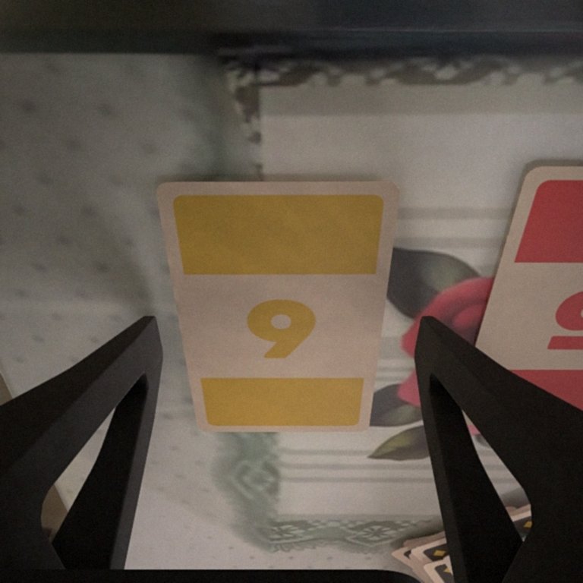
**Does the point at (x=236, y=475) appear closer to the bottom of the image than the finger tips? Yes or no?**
Yes.

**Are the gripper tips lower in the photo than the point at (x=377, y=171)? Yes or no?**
Yes.

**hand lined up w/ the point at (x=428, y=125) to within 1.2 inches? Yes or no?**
No

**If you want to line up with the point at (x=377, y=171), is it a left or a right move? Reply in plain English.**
Relative to the gripper, the point at (x=377, y=171) is on the right.

